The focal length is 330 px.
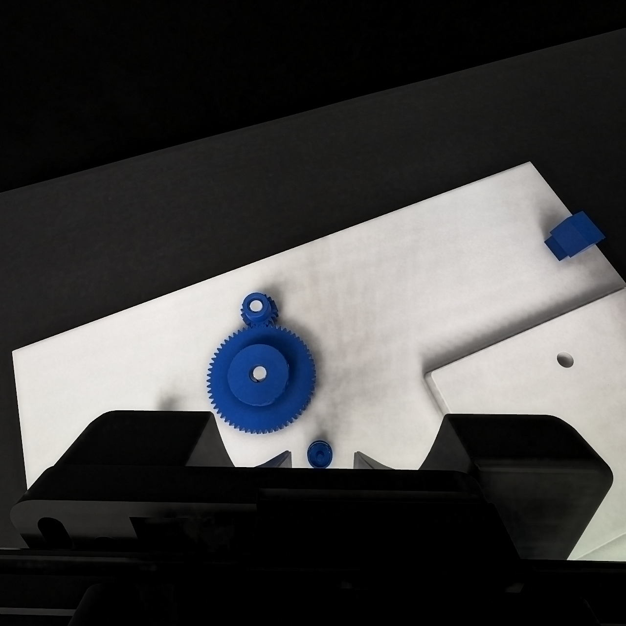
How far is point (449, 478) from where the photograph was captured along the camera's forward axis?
41 millimetres

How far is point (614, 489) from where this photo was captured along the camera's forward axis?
16.4cm

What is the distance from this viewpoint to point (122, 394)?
0.196 metres

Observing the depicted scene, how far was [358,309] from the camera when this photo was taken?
211 millimetres

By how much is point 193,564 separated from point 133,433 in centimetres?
2.0

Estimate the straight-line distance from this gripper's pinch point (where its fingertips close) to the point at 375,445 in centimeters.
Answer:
4.3

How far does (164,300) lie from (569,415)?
0.248 metres

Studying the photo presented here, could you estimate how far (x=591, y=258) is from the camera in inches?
8.67

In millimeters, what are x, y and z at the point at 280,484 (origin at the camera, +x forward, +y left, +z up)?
(41, 4, -22)

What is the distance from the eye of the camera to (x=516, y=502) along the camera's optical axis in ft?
0.156

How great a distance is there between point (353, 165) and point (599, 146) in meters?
0.196

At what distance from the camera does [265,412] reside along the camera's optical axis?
0.182 metres

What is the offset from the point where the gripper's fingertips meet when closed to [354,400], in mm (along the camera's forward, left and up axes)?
(37, -20, 18)

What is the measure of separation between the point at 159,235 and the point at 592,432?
29.5 centimetres

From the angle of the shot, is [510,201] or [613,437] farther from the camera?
[510,201]

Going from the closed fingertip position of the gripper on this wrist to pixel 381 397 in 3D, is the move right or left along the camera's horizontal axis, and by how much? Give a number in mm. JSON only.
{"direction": "right", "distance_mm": 36}

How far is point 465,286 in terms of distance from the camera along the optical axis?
0.215 metres

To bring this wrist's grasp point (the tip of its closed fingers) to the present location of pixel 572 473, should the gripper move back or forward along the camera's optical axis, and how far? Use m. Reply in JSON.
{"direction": "back", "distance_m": 0.112}

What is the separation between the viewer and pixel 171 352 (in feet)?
0.668

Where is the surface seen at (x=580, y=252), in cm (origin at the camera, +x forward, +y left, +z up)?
(20.5, -16.9, 3.8)

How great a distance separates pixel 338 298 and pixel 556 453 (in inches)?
6.75

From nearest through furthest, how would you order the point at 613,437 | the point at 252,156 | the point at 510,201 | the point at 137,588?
the point at 137,588
the point at 613,437
the point at 510,201
the point at 252,156

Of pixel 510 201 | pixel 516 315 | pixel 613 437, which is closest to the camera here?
pixel 613 437

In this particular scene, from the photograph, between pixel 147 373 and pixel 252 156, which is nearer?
pixel 147 373

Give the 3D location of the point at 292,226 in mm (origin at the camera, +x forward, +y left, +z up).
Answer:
(239, 15, 64)

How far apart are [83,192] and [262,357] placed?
0.665 feet
